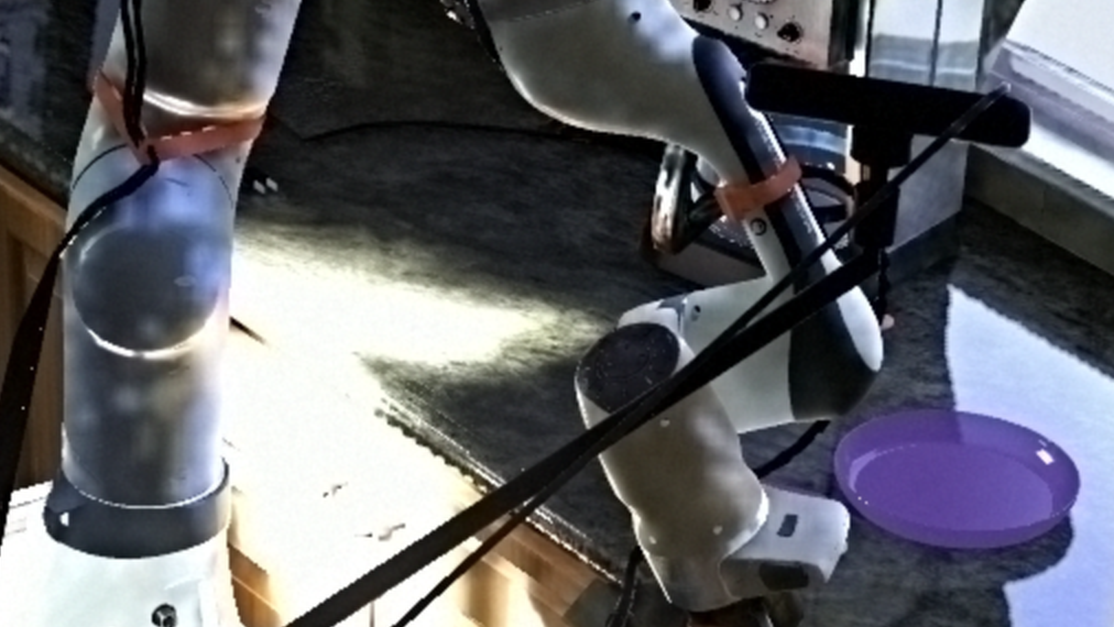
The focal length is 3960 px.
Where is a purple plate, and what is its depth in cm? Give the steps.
Position in the image: (971, 471)
Endpoints: (837, 478), (1080, 478)
Apparent size = 1080 - 837 = 243 px
Actual size ~ 18.3 cm
Depth = focal length * actual size / apparent size = 3960 * 18.3 / 243 = 298.2 cm
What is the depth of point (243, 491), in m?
3.295
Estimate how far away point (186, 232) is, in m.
2.547
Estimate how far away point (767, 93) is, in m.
2.388
